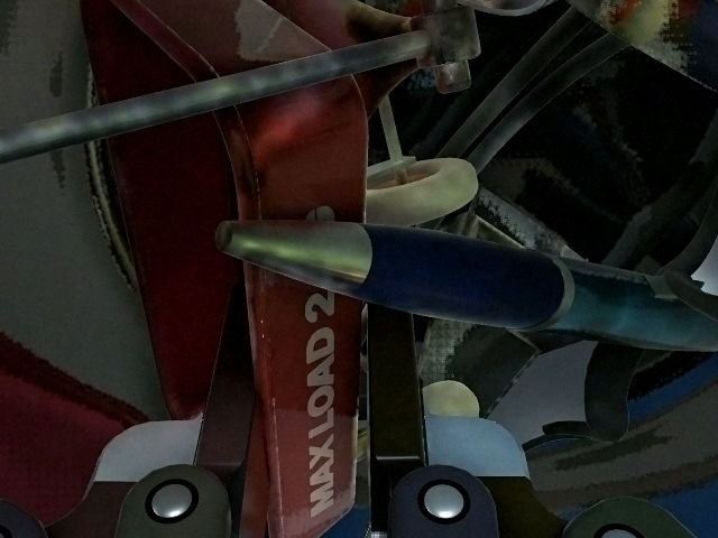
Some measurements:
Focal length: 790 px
depth of the blue pen at <605, 302>
A: 11.9 cm
B: 17.1 cm
-> A
What's the distance to the surface at <172, 107> from the camera position?
A: 4.2 cm
B: 6.3 cm
-> B
Depth check: which is nearer the camera, the surface at <432, 172> or the surface at <92, 228>?
A: the surface at <92, 228>
B: the surface at <432, 172>
-> B
What depth would a depth sensor at the camera report for the surface at <677, 516>?
A: 24.9 cm
B: 16.6 cm
-> B
